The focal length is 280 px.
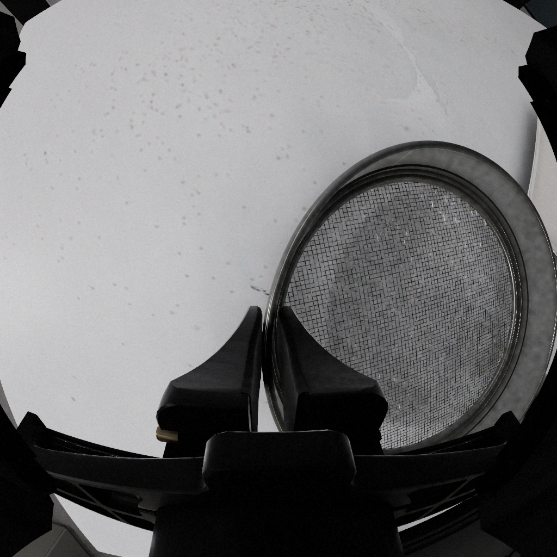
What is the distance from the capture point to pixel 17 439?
0.008 metres

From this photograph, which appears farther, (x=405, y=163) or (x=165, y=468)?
(x=405, y=163)

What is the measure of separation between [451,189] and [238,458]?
0.190 m

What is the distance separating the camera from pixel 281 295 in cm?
14.5

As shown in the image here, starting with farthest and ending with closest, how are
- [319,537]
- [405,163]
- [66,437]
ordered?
1. [405,163]
2. [66,437]
3. [319,537]

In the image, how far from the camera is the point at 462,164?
12.7cm

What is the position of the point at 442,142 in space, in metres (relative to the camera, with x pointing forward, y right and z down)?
(0.110, 0.083, -0.068)

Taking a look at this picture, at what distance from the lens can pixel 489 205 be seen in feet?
0.490

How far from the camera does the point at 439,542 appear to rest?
22.0 cm

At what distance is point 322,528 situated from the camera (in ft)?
0.100

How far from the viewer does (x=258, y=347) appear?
0.328 feet

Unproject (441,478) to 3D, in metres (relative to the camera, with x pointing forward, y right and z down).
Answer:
(0.039, 0.033, 0.041)

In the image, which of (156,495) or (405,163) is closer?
(156,495)

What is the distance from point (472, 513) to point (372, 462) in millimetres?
469

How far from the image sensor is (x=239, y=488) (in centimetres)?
3.2

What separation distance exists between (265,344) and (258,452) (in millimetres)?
77

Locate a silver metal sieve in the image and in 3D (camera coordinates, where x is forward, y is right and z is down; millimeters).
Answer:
(410, 162), at (137, 76, -67)

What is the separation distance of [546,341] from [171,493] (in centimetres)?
23.1
